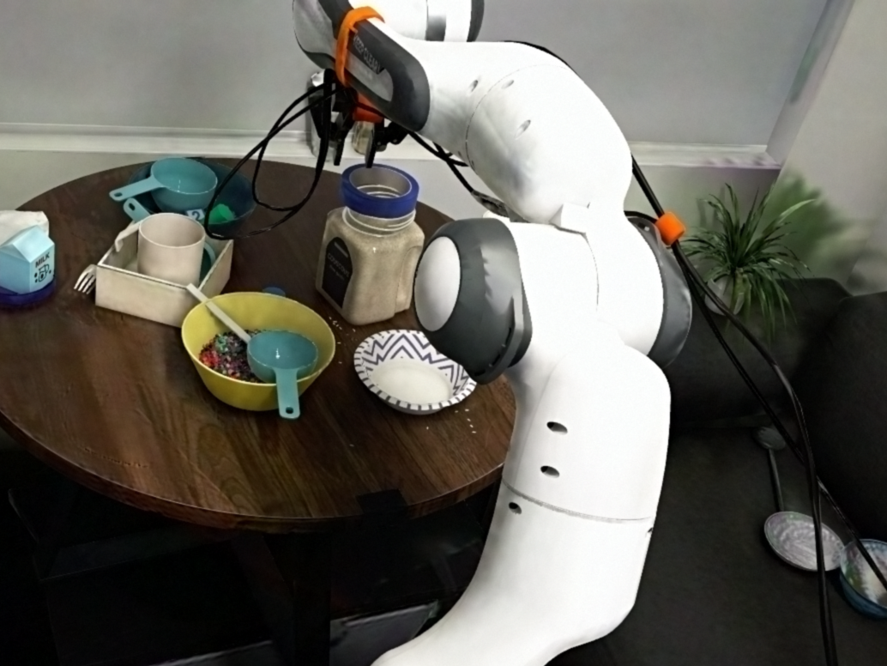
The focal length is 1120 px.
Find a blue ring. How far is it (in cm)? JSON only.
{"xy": [374, 175], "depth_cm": 143.6}
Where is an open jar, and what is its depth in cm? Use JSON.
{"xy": [380, 262], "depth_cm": 138.9}
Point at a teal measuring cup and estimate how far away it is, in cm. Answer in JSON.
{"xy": [174, 184], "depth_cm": 158.5}
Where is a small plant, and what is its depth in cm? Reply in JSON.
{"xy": [738, 292], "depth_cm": 229.9}
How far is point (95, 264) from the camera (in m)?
1.46
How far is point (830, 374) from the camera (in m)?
2.45
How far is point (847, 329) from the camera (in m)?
2.40
